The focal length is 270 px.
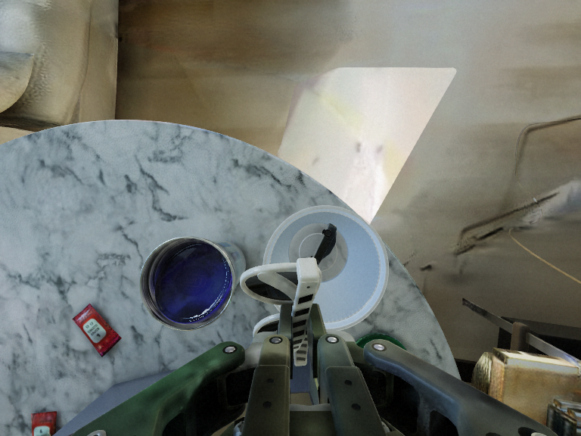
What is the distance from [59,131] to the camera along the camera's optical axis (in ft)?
1.341

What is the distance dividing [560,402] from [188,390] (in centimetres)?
54.7

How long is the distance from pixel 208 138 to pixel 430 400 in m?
0.393

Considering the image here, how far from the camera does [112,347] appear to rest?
15.74 inches

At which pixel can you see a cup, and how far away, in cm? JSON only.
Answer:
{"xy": [147, 278], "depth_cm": 28.3}

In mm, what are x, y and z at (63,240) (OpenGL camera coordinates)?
(-344, -34, -406)

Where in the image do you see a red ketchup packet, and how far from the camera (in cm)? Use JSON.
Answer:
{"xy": [94, 331], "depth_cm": 39.3}

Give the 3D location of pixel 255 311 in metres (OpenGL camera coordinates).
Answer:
(-0.051, -0.136, -0.388)

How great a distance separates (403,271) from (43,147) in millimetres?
569

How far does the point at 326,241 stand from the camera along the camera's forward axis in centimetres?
34.8

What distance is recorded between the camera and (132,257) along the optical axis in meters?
0.400

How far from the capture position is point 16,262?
0.410 m

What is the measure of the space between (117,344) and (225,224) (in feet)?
0.796

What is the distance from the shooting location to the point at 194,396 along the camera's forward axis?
0.090m

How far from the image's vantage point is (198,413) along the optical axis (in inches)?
4.01

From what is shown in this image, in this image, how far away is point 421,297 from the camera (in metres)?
0.376

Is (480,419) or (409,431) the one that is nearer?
(480,419)

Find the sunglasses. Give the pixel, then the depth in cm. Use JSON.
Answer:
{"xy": [285, 279], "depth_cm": 13.2}

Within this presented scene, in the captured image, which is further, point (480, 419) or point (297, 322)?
point (297, 322)

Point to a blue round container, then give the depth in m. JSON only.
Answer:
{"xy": [184, 289], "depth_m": 0.282}

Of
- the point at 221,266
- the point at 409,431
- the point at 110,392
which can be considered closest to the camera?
the point at 409,431
